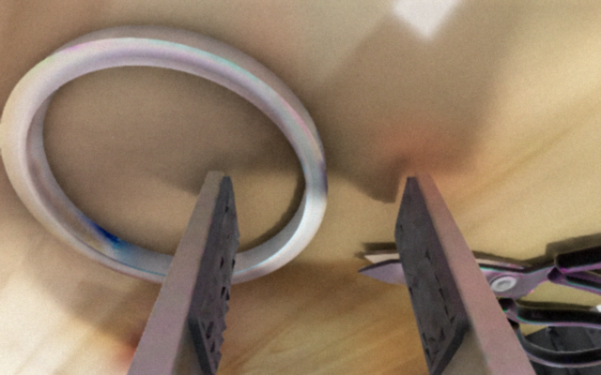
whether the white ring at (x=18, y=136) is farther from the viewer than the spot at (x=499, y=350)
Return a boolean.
true

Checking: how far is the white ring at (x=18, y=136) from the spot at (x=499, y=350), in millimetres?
120mm

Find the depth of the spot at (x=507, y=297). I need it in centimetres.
15.4cm

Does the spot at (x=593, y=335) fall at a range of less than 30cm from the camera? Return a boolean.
false

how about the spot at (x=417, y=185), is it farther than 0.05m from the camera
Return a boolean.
true

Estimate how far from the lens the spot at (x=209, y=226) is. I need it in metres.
0.089m

